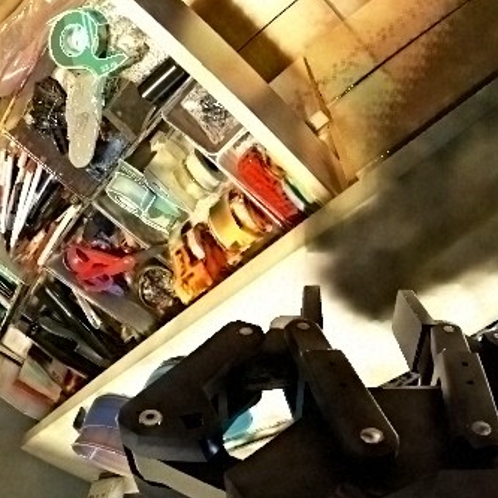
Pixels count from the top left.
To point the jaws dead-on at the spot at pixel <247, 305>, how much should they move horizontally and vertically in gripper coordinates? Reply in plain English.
To center the spot at pixel <247, 305> on the tool axis, the gripper moves 6.8 centimetres to the left and 5.8 centimetres down.

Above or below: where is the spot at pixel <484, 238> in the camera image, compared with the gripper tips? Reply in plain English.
In the camera image, the spot at pixel <484, 238> is above the gripper tips.

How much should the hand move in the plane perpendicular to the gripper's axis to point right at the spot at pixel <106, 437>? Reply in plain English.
The in-plane displacement between the gripper axis and the spot at pixel <106, 437> amounts to 23.0 centimetres to the left and 21.9 centimetres down.

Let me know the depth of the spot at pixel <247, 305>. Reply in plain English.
The spot at pixel <247, 305> has a depth from the camera of 30.6 centimetres.

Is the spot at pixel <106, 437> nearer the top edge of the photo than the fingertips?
No.

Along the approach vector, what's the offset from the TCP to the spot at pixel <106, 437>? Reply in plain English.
The forward distance from the fingertips along the gripper's axis to the spot at pixel <106, 437> is 10.9 centimetres.

